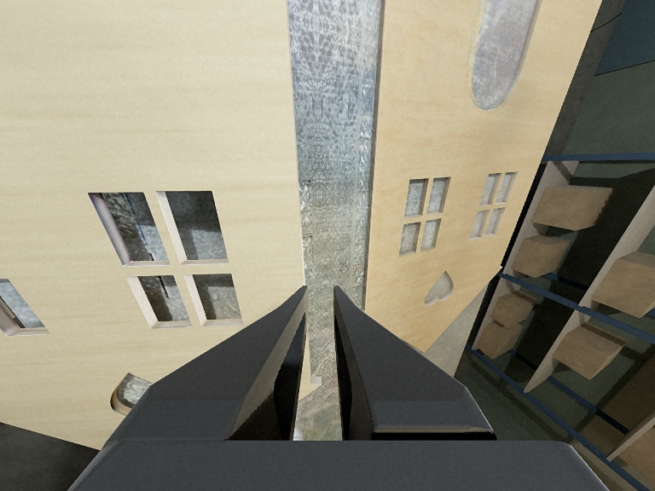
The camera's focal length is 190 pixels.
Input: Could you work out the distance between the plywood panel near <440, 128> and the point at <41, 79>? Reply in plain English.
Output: It comes to 57.7 cm.
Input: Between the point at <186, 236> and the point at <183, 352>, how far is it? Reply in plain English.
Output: Approximately 19.1 cm.
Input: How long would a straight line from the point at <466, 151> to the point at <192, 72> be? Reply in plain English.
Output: approx 56.3 cm
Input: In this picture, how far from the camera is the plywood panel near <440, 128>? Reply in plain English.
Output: About 42.2 cm from the camera.
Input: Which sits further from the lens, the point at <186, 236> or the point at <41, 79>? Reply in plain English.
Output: The point at <186, 236> is further.
